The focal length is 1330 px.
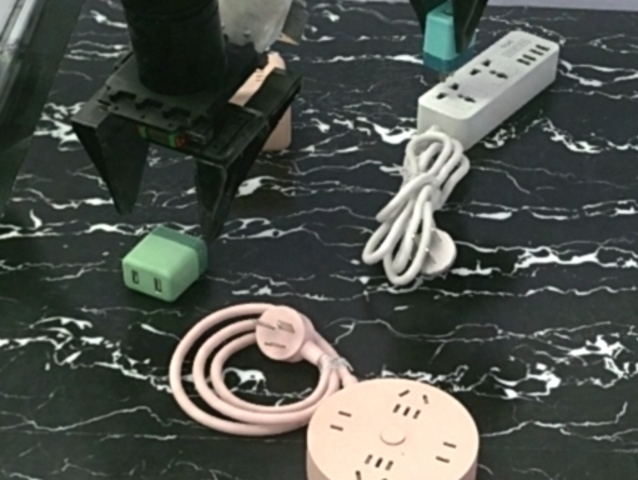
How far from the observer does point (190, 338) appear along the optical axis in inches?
34.26

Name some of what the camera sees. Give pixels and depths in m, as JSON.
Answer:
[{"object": "green block", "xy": [166, 279], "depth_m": 0.900}, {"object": "light blue block", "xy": [441, 38], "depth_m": 1.033}, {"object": "pink round power strip", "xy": [353, 436], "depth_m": 0.770}, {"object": "coiled white cable", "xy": [440, 246], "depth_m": 0.920}, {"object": "white power strip", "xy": [455, 101], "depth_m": 1.070}]

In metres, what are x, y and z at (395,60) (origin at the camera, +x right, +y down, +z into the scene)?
(0.068, -0.158, 1.186)

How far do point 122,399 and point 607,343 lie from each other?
1.053ft

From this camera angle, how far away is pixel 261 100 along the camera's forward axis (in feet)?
2.866

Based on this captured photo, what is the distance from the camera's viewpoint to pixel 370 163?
41.53 inches

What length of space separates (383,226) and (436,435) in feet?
0.718

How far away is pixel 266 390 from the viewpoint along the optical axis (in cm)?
84.5

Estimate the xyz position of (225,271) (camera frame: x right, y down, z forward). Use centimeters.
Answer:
(-6.6, 2.3, 94.3)

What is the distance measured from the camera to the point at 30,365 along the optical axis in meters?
0.864

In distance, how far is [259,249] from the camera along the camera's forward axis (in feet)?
3.163

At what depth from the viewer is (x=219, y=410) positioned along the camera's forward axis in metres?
0.815

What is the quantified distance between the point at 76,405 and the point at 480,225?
1.087 ft

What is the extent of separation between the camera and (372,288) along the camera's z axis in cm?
92.9

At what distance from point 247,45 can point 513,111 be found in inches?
12.51
